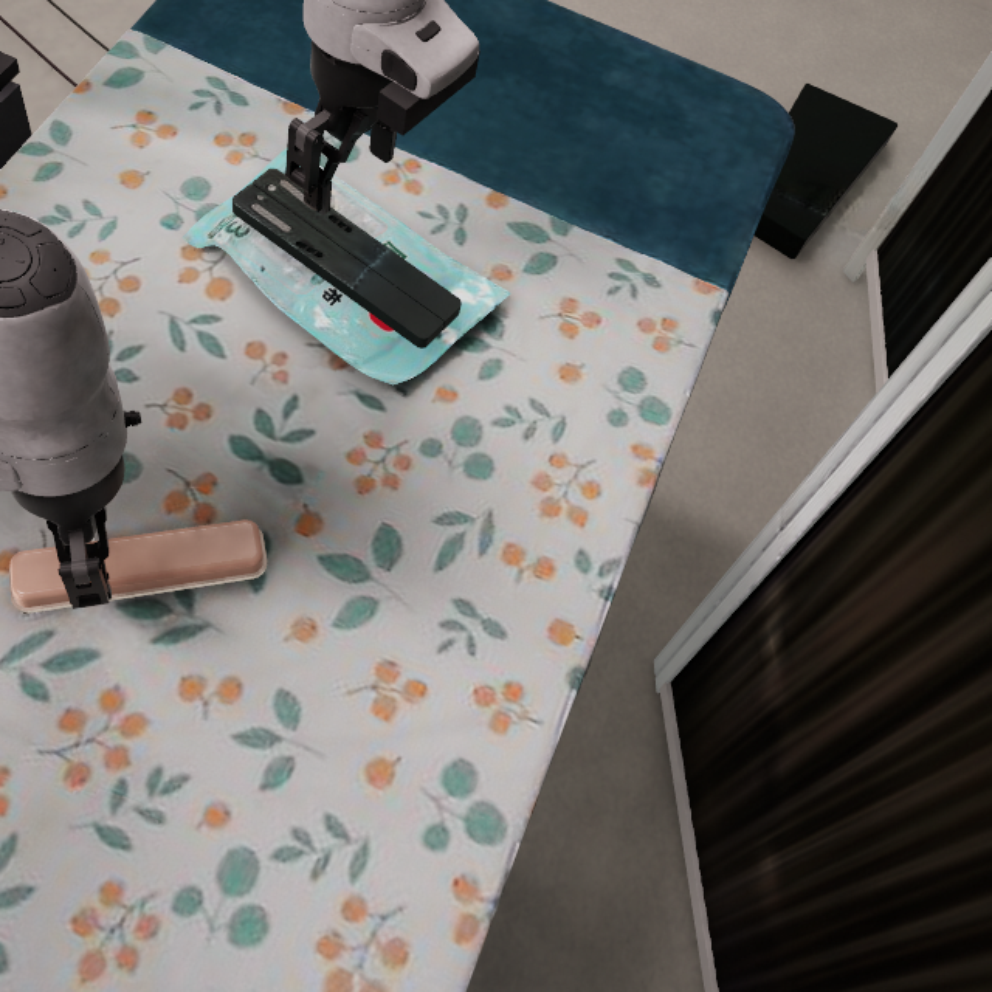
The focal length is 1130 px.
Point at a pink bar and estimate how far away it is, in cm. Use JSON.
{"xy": [140, 564], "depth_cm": 89.5}
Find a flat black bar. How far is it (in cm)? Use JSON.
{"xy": [391, 278], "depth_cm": 105.7}
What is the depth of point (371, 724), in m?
0.891
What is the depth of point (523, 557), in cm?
98.5
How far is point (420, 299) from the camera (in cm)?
105.1
